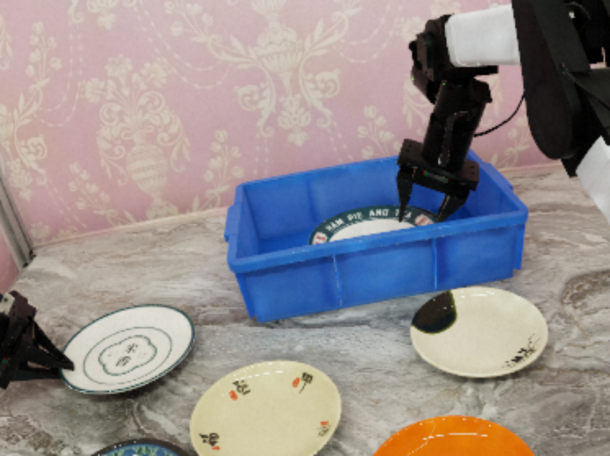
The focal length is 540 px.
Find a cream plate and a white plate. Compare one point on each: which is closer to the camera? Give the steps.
Cream plate: pixel (481, 319), depth ≈ 59.9 cm
White plate: pixel (123, 335), depth ≈ 68.3 cm
Depths: 59.9 < 68.3
Closer: cream plate
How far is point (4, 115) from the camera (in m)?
0.871
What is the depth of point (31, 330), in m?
0.577
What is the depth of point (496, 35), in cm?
41.4
